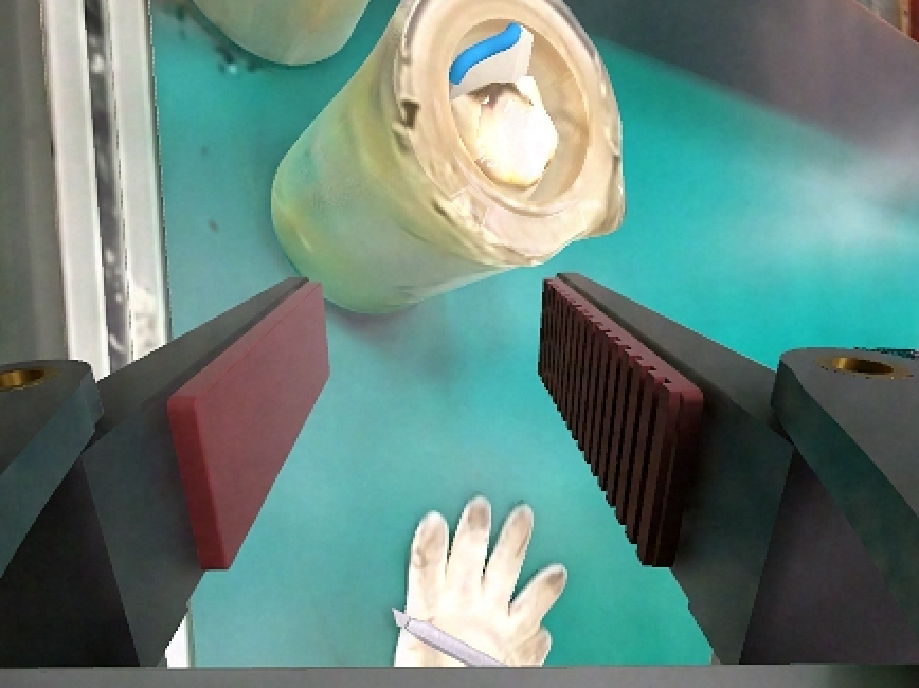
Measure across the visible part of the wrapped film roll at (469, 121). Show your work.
Physical size: about 18.0 cm
Edges: (273, 184), (609, 77)
Size in pixels = sqrt((609 - 273)^2 + (184 - 77)^2) = 353 px
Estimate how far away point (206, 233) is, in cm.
31.6
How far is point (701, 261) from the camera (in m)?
0.56
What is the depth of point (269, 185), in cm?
33.5
